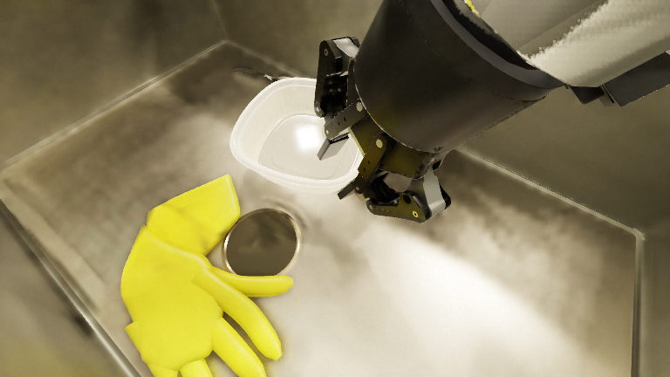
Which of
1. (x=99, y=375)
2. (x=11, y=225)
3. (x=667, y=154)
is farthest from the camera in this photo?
(x=11, y=225)

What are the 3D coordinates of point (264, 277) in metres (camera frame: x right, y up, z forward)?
(-0.071, -0.090, 0.235)

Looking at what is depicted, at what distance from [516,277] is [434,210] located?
0.183 metres

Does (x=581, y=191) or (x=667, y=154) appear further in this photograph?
(x=581, y=191)

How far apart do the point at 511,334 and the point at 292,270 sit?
0.216 m

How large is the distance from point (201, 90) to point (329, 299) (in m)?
0.383

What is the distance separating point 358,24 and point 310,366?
1.226ft

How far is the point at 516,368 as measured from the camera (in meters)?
0.203

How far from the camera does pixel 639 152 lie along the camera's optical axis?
22.0 centimetres

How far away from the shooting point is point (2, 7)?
250 millimetres

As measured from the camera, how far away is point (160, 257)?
23.3 centimetres

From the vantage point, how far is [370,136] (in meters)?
0.153

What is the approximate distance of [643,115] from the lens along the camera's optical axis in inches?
7.90

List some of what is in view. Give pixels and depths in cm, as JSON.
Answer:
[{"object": "yellow rubber glove", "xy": [172, 270], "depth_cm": 22.8}]

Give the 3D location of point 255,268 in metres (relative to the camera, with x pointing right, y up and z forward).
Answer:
(-0.083, -0.083, 0.242)

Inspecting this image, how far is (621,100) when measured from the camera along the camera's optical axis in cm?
10.5

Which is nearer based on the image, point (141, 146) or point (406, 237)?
point (406, 237)

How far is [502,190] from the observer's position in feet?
0.968
